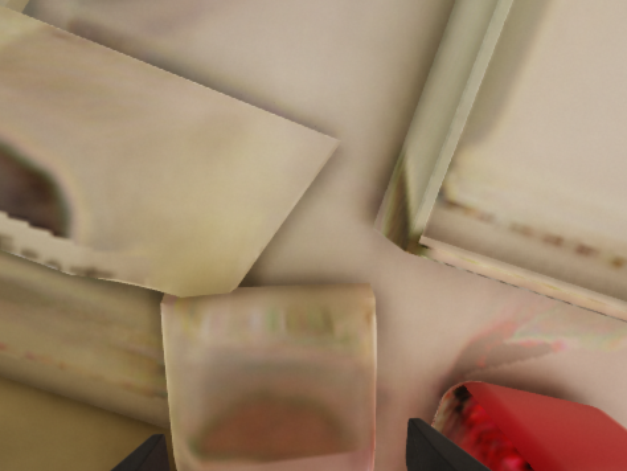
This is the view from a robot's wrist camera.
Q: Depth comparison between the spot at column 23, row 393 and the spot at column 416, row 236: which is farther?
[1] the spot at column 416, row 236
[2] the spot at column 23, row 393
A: [2] the spot at column 23, row 393
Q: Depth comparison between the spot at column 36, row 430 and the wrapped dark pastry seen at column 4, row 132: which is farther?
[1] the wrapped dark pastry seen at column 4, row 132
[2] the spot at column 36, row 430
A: [2] the spot at column 36, row 430
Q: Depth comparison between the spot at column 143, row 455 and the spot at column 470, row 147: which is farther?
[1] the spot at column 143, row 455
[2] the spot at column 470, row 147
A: [2] the spot at column 470, row 147
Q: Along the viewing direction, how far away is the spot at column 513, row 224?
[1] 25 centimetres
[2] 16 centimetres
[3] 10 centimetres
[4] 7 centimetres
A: [2] 16 centimetres
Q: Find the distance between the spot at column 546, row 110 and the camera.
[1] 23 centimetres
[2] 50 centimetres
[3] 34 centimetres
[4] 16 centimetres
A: [4] 16 centimetres
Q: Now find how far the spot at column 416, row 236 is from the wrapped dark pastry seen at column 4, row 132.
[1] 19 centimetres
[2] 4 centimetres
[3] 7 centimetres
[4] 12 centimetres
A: [4] 12 centimetres
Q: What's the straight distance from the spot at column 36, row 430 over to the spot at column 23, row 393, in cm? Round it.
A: 2 centimetres.
